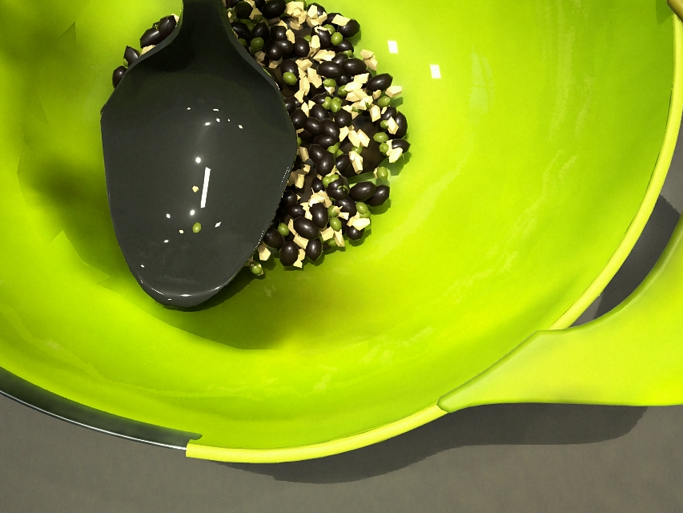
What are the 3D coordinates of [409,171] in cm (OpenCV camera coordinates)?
(2.2, -2.8, 21.7)

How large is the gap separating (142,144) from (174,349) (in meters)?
0.063

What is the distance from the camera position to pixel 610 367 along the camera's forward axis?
125 mm

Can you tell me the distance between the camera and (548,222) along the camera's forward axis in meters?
0.175

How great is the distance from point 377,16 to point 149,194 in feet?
0.312

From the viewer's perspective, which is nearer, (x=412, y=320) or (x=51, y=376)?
(x=51, y=376)

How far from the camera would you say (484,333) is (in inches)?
6.33

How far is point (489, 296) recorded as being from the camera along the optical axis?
17.6cm

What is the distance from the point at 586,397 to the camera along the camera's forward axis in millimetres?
125

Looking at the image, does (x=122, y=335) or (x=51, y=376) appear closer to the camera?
(x=51, y=376)

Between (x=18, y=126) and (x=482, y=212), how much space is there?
13.9 centimetres

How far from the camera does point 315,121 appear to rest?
211mm

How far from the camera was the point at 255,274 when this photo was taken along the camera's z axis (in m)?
0.211

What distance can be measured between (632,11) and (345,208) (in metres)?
0.095

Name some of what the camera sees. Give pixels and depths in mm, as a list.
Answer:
- dark utensil [217,113]: 210 mm

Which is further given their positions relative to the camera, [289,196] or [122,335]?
[289,196]

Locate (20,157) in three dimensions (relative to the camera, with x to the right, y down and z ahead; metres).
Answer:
(-0.094, -0.029, 0.199)

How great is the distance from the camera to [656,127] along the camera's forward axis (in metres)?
0.139
